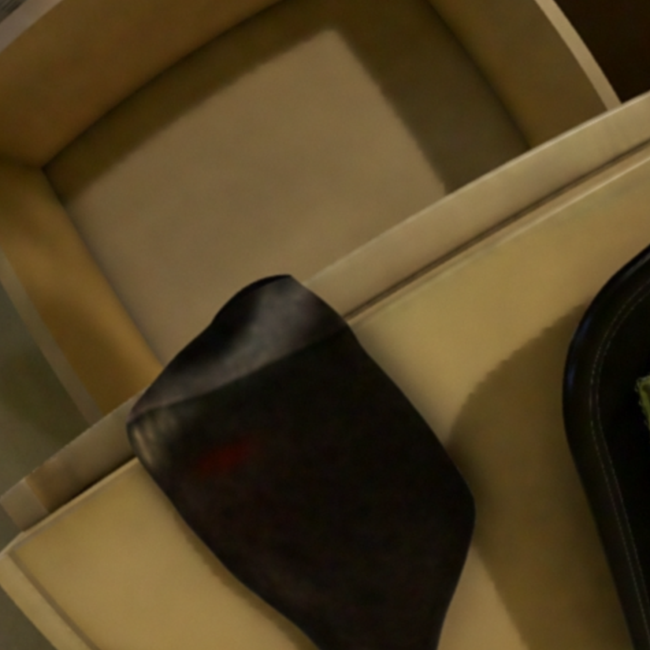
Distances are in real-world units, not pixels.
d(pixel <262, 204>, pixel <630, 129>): 23.5 cm
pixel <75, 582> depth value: 15.9 cm
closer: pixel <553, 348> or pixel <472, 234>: Pixel <553, 348>
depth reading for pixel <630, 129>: 17.2 cm
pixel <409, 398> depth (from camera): 15.0 cm
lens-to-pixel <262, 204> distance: 33.7 cm
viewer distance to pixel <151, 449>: 13.9 cm
